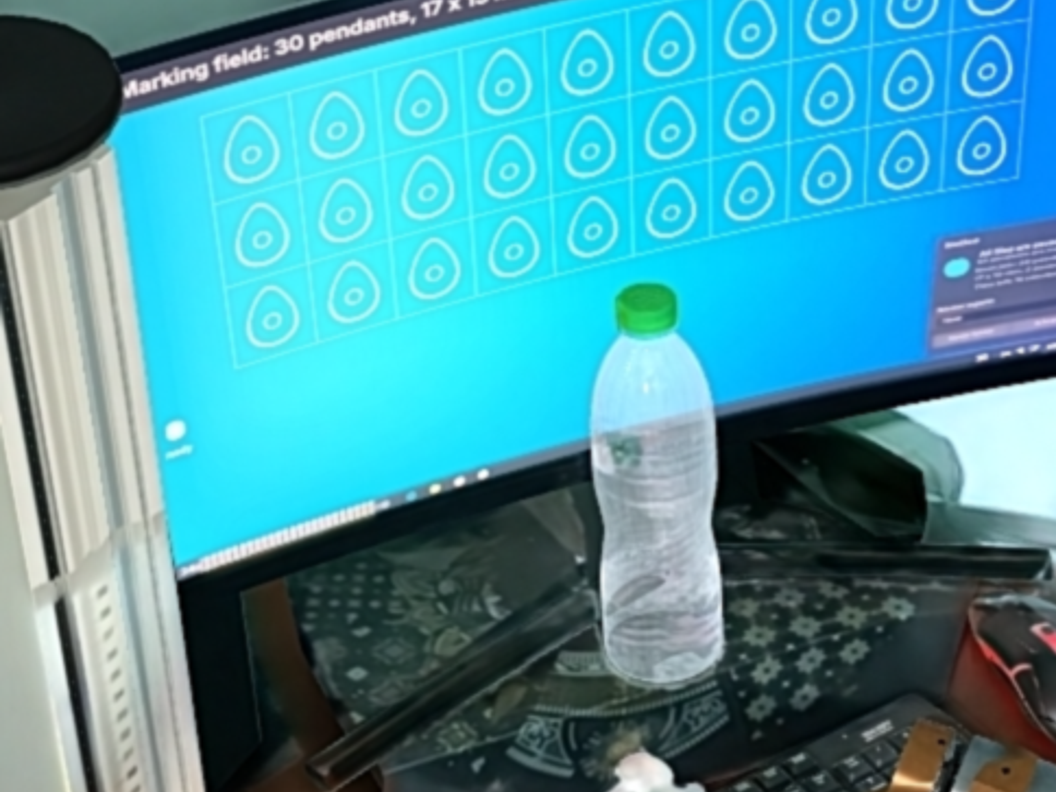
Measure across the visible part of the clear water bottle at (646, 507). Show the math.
Physical span ≈ 6.0 cm
Edges: (600, 510), (713, 504)
Span in the image = sqrt((713 - 600)^2 + (510 - 504)^2) = 113 px
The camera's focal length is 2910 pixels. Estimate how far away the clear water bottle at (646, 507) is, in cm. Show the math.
Depth = focal length * physical span / span in the image = 2910 * 6.0 / 113 = 154.5 cm
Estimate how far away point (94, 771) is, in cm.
111.8
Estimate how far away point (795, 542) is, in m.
1.696
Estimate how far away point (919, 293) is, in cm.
158.3
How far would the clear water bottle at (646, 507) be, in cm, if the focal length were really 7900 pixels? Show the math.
Depth = focal length * physical span / span in the image = 7900 * 6.0 / 113 = 419.5 cm
